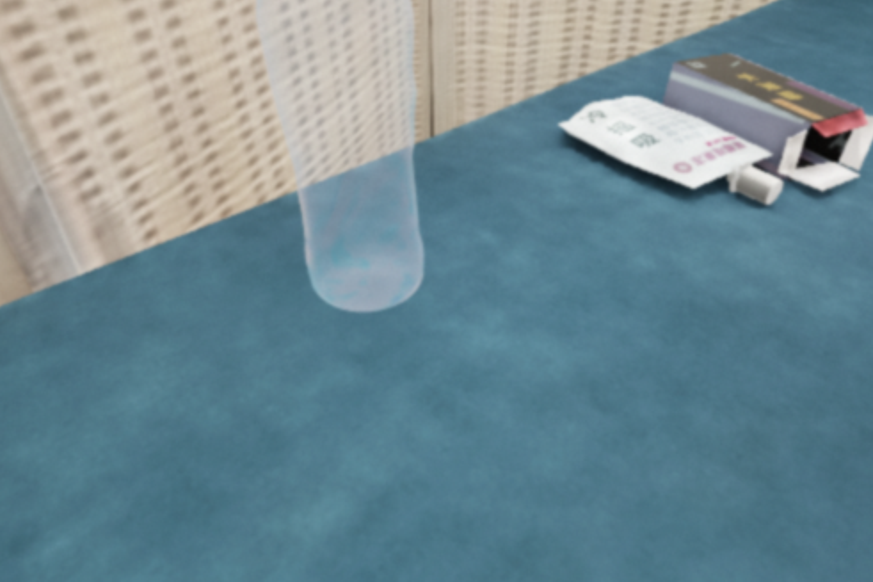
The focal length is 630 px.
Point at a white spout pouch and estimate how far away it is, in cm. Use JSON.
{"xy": [697, 157], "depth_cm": 38.6}
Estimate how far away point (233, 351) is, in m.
0.277
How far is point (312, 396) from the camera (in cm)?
25.8
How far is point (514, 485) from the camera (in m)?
0.228
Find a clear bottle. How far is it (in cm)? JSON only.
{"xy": [358, 194], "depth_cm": 25.0}
